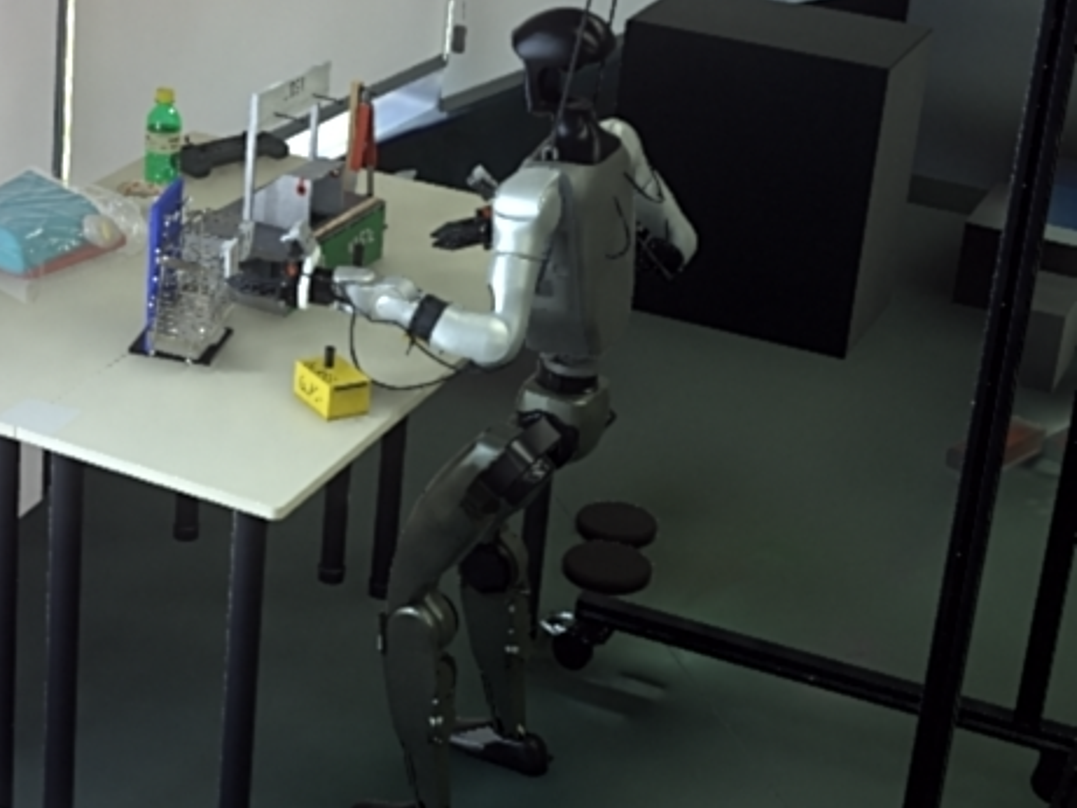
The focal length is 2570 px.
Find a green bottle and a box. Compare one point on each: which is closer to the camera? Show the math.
Green bottle: at (162, 159), depth ≈ 422.3 cm
Box: at (328, 381), depth ≈ 343.7 cm
Comparison: 343.7 < 422.3
Closer to the camera: box
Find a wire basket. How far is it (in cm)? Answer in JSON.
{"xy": [199, 328], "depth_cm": 360.9}
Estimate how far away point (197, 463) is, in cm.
330.1
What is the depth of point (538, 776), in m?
4.071
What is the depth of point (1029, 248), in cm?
285.0
